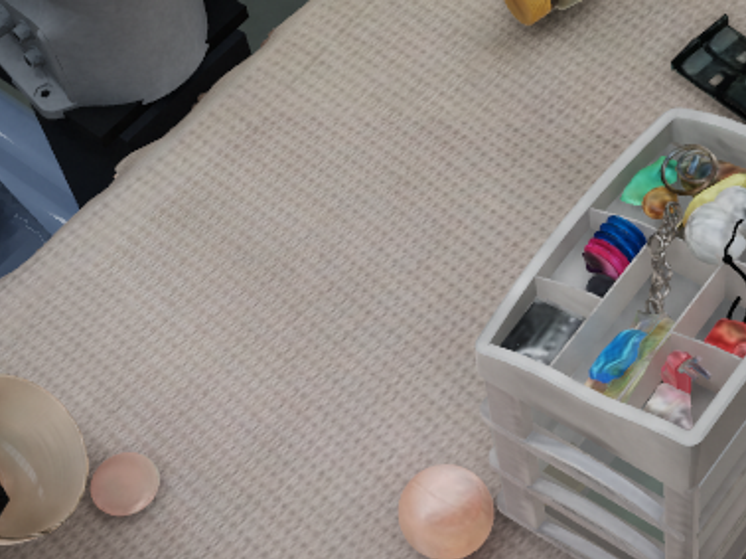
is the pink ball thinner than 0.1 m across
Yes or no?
yes
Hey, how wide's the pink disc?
That'd be about 0.050 m.
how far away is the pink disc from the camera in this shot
Roughly 1.227 m.
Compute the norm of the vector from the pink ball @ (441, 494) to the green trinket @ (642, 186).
It's about 0.237 m.
